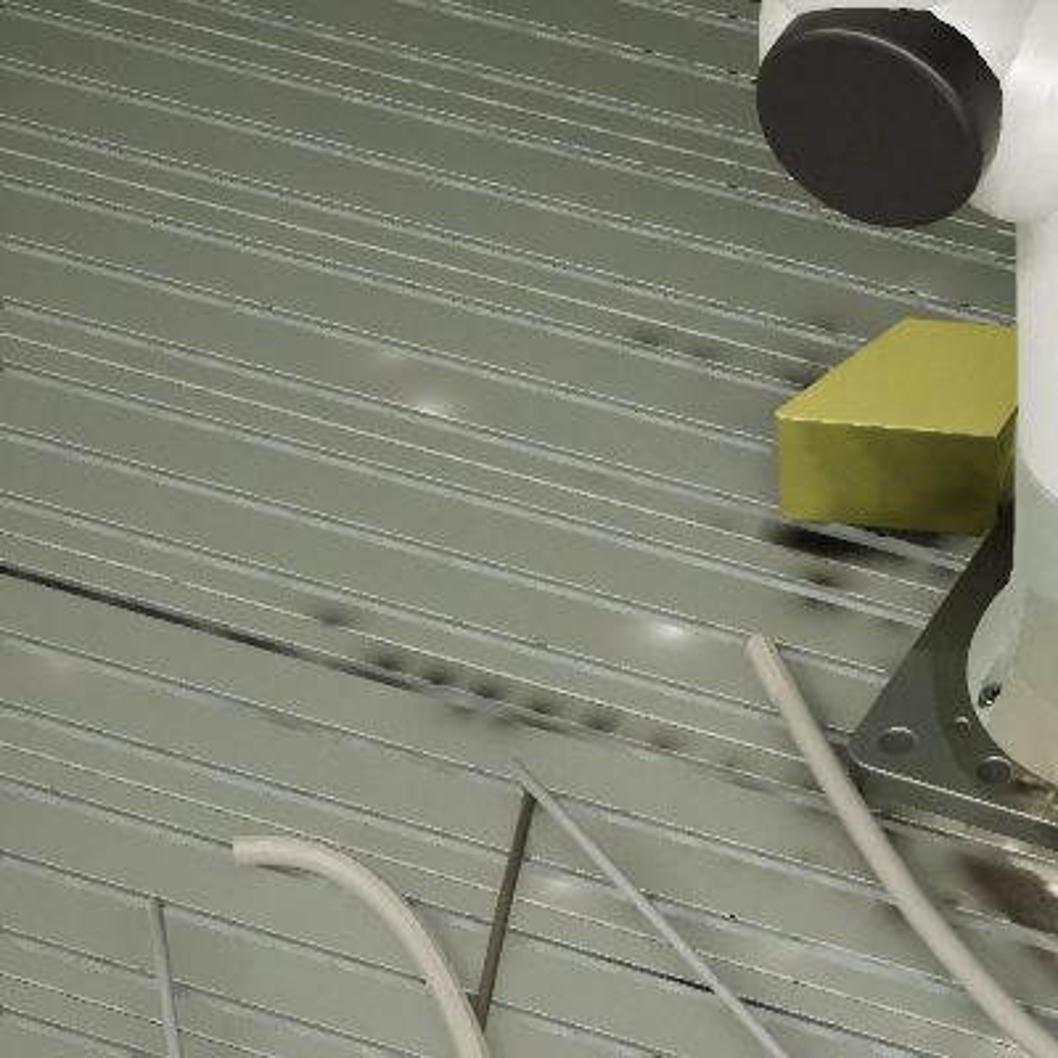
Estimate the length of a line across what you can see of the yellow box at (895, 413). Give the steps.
True size: about 9.4 cm
Edges: (892, 528), (899, 320)
Size in pixels = sqrt((899 - 892)^2 + (528 - 320)^2) = 208 px
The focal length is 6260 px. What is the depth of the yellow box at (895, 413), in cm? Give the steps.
Depth = focal length * true size / size in pixels = 6260 * 9.4 / 208 = 282.9 cm
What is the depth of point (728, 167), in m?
2.978
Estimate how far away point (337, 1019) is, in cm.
257.0
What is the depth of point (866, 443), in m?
2.750
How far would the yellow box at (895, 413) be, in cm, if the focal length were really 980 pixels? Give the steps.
Depth = focal length * true size / size in pixels = 980 * 9.4 / 208 = 44.3 cm
